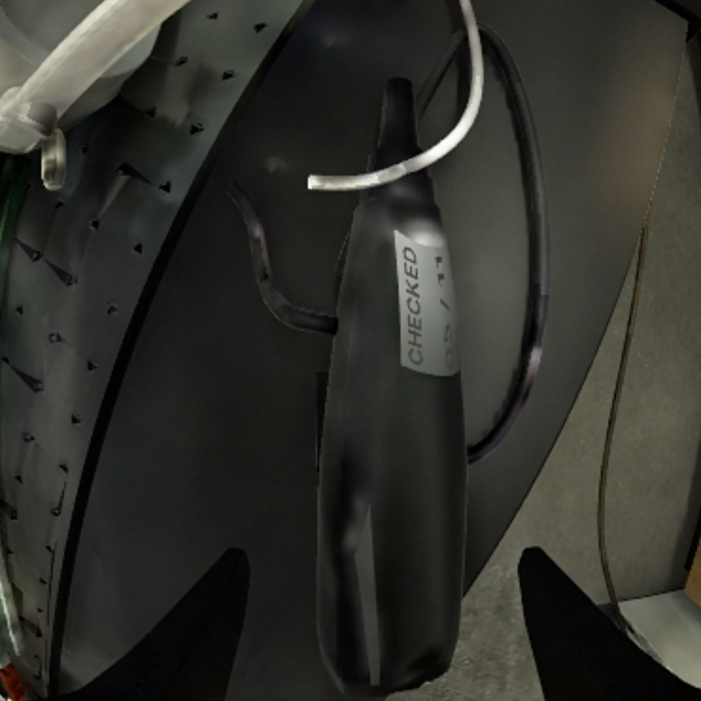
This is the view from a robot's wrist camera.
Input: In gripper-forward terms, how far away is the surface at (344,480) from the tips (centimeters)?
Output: about 1.9 cm
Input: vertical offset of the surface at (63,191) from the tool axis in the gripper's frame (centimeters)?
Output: 8.8 cm up
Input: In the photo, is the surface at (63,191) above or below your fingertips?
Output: above
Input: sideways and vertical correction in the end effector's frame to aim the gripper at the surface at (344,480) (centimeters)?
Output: 1.1 cm to the left, then 1.4 cm up
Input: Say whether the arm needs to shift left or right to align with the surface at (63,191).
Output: left
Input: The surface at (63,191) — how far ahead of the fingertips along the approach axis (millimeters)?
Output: about 91 mm
